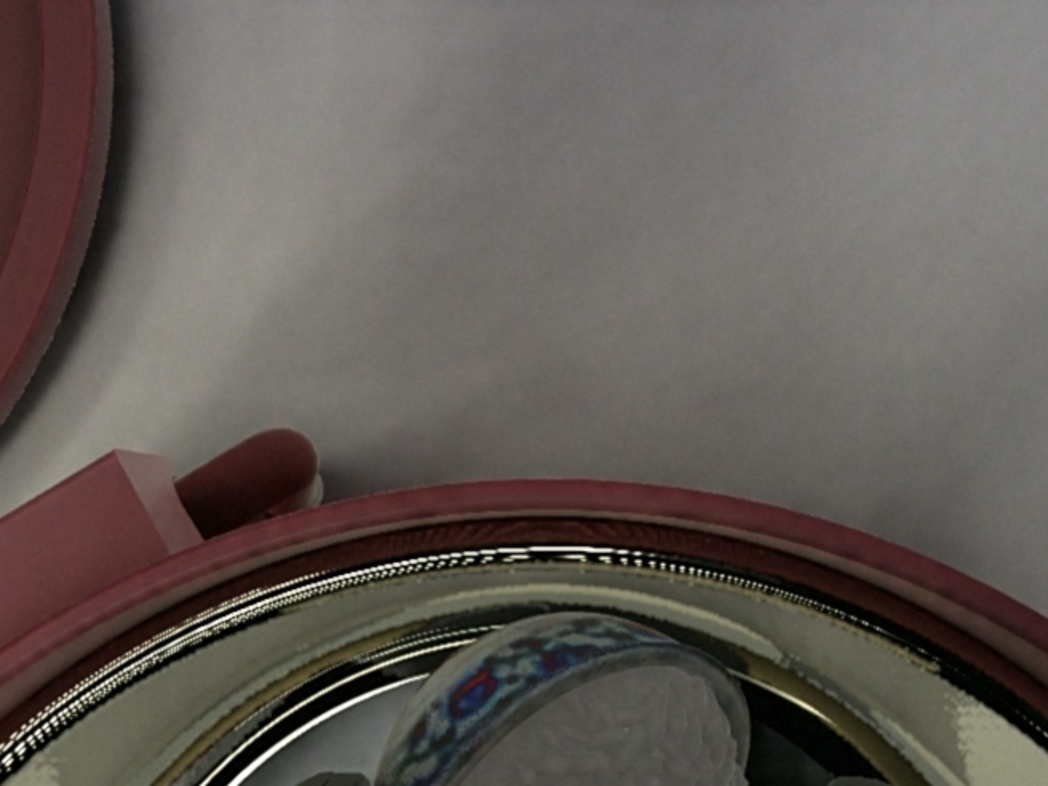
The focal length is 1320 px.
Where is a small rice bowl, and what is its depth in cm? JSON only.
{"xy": [606, 761], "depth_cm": 12.3}
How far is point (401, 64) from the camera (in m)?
0.168
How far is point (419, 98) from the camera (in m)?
0.168
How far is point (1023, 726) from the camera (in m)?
0.110
